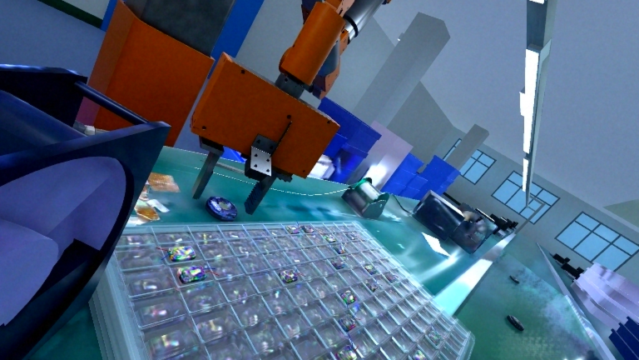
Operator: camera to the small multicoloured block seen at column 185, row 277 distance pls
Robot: Approx. 9.4 in
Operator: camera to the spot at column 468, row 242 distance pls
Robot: Approx. 44.5 in
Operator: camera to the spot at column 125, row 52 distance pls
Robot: Approx. 17.6 in
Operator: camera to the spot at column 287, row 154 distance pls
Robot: Approx. 14.2 in
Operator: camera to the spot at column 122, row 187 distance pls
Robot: Approx. 6.5 in
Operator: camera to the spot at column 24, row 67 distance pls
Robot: Approx. 4.8 in
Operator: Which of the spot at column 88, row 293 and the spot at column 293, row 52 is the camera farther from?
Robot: The spot at column 293, row 52
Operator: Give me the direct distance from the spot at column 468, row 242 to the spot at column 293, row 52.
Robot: Approx. 43.3 in
